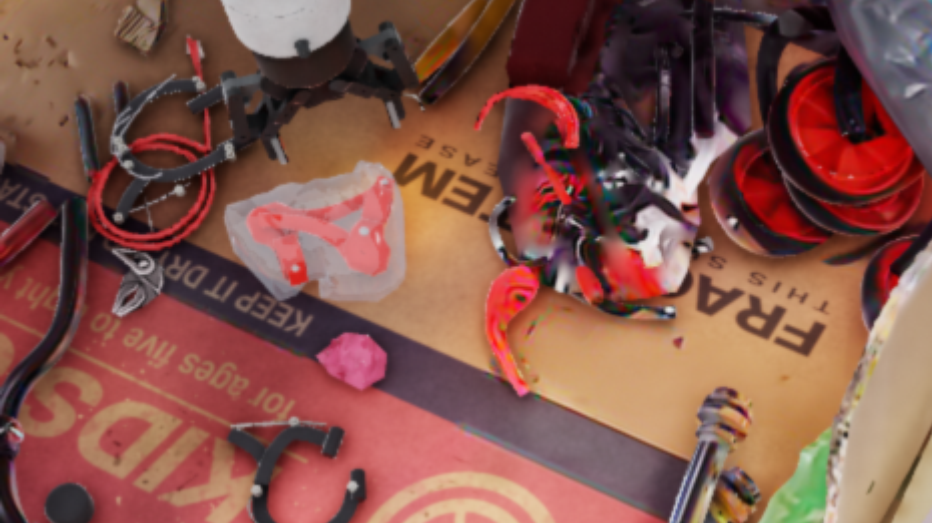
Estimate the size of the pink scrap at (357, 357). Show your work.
Actual span ≈ 4.4 cm
Edges: (337, 378), (374, 341)
Span in the image = √((374 − 337)² + (378 − 341)²) = 52 px
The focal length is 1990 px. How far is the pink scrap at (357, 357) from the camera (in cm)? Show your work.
Distance = focal length × actual span / span in the image = 1990 × 4.4 / 52 = 168.4 cm
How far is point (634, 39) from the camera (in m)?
1.79
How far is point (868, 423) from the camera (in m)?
1.40
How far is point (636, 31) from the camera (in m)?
1.80
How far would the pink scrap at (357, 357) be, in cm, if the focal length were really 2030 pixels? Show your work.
Distance = focal length × actual span / span in the image = 2030 × 4.4 / 52 = 171.8 cm
